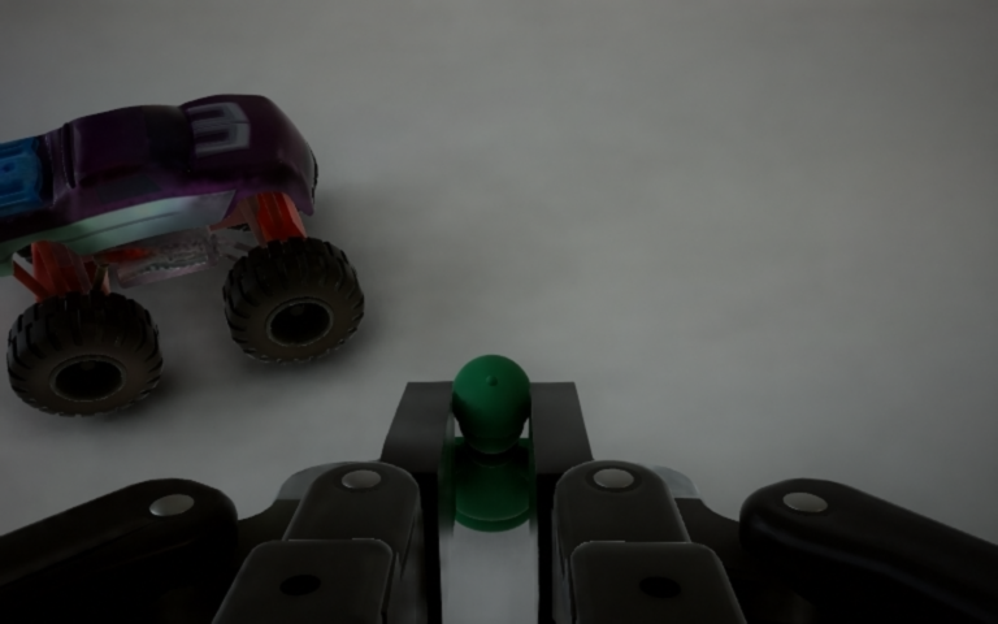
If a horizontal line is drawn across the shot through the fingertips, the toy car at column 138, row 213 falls above it.
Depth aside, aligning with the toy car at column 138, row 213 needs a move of 6.5 centimetres left and 3.0 centimetres up.
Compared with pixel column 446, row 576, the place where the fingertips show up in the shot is higher.
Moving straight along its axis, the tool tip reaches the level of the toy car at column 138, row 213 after 3.6 centimetres.
